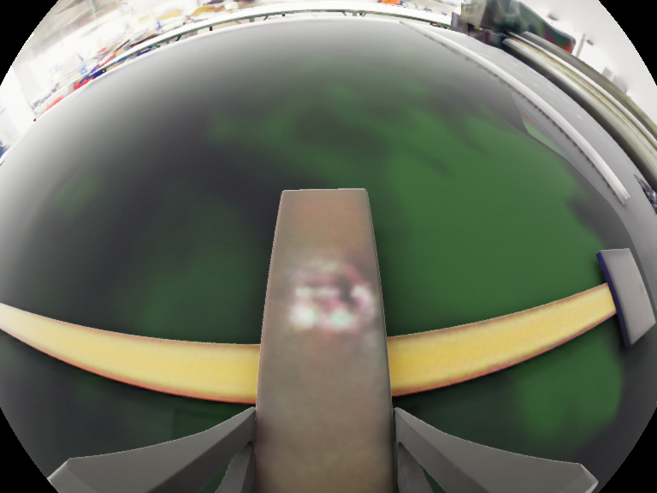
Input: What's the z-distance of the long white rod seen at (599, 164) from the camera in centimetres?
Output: Around 25.2 cm.
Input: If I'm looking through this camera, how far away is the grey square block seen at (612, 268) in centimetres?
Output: Approximately 13.1 cm.
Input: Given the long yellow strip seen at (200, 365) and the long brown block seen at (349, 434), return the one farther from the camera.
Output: The long yellow strip lies farther out.
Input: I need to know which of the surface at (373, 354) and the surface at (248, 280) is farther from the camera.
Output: The surface at (248, 280) sits farther back.
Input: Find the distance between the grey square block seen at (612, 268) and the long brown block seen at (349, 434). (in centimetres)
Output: Straight line: 28.0 cm.
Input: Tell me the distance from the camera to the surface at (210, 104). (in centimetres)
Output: Depth: 29.1 cm.
